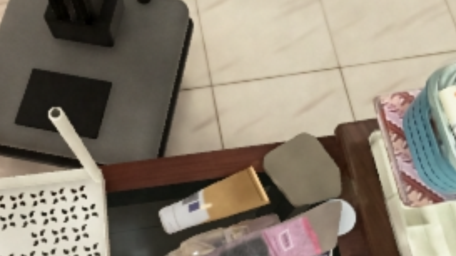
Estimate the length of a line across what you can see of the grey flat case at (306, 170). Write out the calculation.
Physical size ~ 10.3 cm
Edge pixels: (282, 190), (329, 154)
Apparent size = sqrt((329 - 282)**2 + (190 - 154)**2) = 59 px
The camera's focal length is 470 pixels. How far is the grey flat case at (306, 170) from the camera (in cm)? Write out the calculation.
Depth = focal length * physical size / apparent size = 470 * 10.3 / 59 = 82.1 cm
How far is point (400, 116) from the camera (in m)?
0.631
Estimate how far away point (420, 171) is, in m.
0.592
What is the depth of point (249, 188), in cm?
77.4
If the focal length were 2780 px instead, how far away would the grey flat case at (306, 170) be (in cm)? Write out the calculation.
Depth = focal length * physical size / apparent size = 2780 * 10.3 / 59 = 485.3 cm
